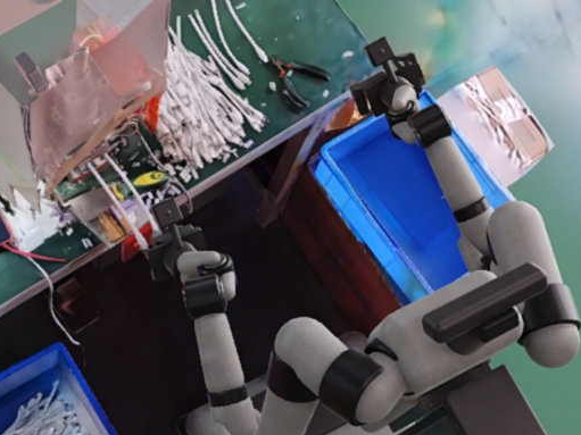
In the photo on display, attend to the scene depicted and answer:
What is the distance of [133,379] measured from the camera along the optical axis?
2897 millimetres

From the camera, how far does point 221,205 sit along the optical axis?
3081mm

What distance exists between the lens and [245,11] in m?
2.428

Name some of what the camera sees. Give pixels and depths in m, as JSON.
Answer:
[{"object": "blue crate", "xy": [349, 141], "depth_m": 2.696}, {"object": "tall translucent box", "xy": [67, 21], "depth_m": 1.709}]

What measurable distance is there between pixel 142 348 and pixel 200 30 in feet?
2.899

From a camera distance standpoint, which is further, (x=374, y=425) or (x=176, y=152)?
(x=176, y=152)

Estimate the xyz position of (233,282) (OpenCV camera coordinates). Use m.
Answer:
(-0.091, 0.103, 1.939)

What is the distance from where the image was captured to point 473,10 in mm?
3393

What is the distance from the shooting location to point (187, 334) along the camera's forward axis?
295.6 centimetres

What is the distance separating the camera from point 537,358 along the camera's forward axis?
5.788ft

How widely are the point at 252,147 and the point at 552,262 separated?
0.728 m

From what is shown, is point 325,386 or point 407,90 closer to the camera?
point 325,386

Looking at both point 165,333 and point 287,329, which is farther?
point 165,333

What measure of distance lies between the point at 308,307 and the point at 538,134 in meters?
0.696

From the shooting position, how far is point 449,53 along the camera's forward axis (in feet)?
10.942

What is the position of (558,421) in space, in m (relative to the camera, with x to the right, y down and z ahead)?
(0.663, 0.506, 3.041)

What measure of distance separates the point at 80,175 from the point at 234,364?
487 millimetres

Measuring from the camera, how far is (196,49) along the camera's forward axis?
2.383 metres
